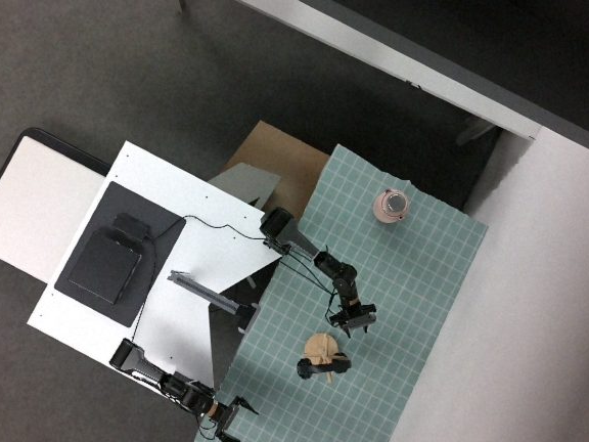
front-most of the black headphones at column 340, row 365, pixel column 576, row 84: pixel column 576, row 84
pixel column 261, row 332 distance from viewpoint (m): 3.24
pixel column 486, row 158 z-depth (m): 4.00
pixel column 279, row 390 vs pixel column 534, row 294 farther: pixel column 279, row 390
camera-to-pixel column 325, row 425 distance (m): 3.23
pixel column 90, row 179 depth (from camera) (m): 3.22
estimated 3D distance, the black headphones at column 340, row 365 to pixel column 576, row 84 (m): 1.88
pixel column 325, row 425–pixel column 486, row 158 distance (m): 1.43
